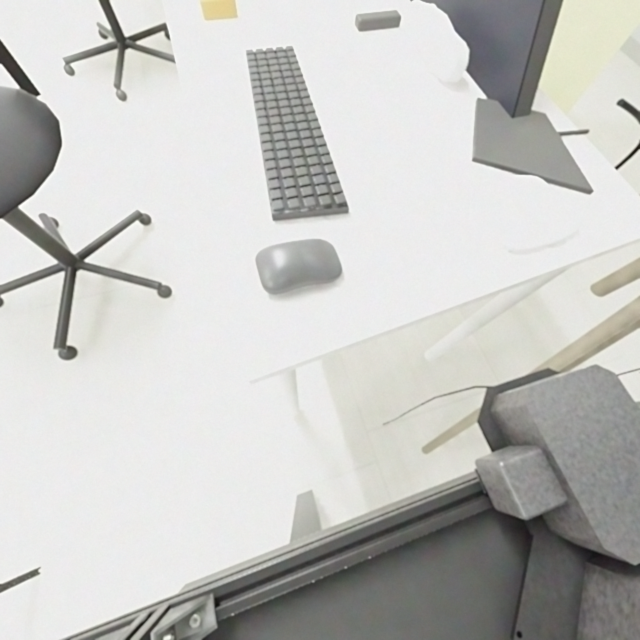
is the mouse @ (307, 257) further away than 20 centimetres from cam yes
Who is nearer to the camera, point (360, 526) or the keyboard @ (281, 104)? point (360, 526)
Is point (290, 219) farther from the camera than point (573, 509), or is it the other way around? point (290, 219)
